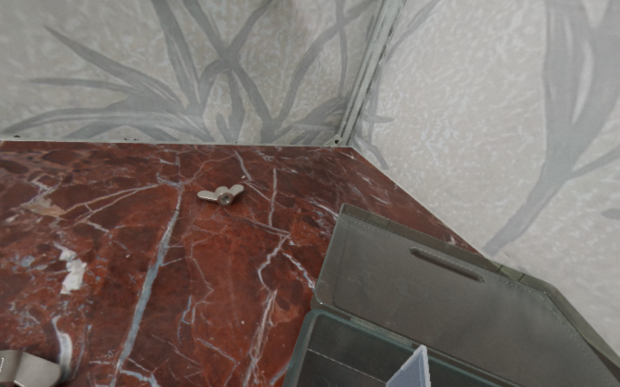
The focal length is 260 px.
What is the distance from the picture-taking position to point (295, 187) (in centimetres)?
39.5

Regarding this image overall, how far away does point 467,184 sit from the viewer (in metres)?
0.436

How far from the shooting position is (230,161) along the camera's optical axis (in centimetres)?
40.5

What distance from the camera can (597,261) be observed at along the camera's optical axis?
1.032ft

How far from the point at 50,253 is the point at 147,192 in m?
0.105

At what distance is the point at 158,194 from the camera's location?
30.2 cm

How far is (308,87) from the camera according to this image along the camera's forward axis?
0.550 metres

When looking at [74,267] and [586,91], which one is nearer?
[74,267]

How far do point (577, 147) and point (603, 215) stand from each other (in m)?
0.087

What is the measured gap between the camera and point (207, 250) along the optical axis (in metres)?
0.257

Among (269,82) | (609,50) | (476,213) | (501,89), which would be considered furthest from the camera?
(269,82)

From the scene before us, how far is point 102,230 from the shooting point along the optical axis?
0.244 meters

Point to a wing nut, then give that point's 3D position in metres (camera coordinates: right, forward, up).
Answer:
(7, 370), at (-0.162, 0.139, -0.095)

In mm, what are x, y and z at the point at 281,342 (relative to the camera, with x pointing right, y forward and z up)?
(-22, 204, -118)

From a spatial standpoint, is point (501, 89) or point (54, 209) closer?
point (54, 209)

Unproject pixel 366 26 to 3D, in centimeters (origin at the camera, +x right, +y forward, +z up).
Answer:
(11.1, 53.0, 33.2)

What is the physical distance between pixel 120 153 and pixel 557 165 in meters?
0.572

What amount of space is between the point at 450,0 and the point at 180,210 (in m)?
0.522
